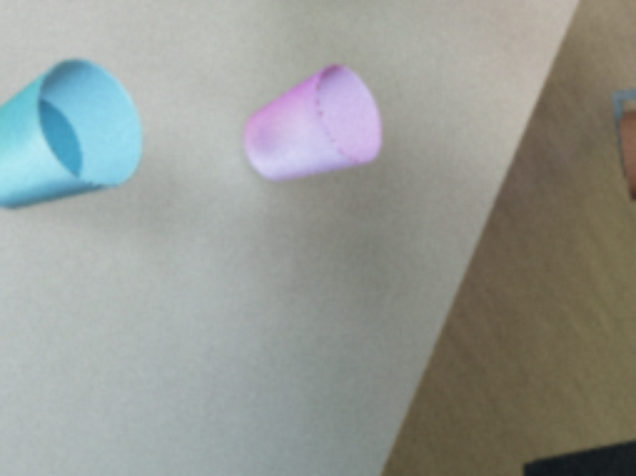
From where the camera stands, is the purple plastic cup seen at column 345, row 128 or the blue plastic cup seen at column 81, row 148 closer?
blue plastic cup
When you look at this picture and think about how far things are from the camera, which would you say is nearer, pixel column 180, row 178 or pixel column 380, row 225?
pixel column 180, row 178
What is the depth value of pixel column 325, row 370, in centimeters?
94.3
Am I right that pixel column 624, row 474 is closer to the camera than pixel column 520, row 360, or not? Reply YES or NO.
YES
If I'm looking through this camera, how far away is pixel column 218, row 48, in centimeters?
94.5
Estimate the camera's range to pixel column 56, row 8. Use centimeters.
82.4
